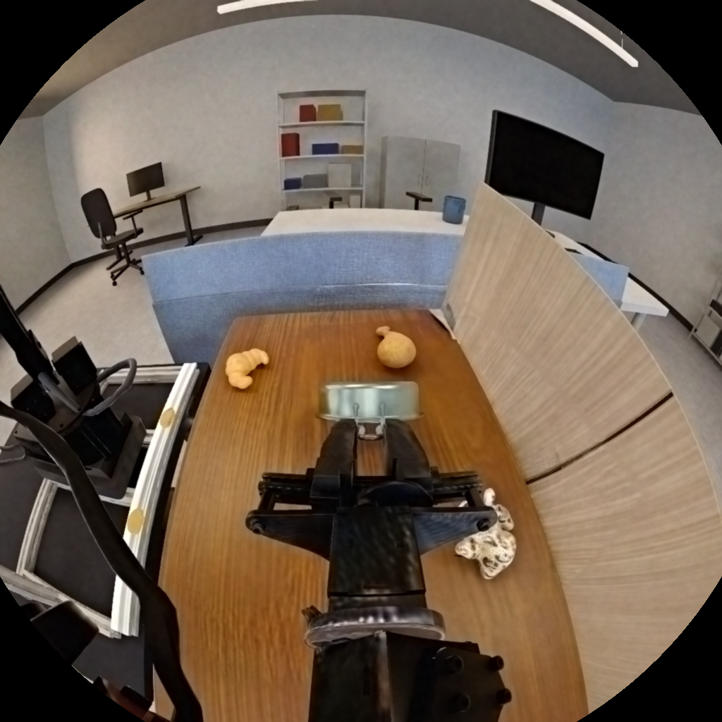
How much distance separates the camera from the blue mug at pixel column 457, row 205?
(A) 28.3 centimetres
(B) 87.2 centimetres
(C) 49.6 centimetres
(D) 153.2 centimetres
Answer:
B
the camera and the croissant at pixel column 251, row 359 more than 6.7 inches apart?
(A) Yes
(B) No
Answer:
A
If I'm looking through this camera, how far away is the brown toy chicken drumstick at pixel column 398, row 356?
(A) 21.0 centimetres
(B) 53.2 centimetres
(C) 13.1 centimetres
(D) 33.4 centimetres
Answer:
D
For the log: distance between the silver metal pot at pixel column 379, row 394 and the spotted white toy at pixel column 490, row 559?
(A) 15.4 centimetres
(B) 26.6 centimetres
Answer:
A
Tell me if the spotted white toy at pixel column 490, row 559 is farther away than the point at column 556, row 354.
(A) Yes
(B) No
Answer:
B
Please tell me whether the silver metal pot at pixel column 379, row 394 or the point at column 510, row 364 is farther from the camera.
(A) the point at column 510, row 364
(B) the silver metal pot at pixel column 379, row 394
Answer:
A
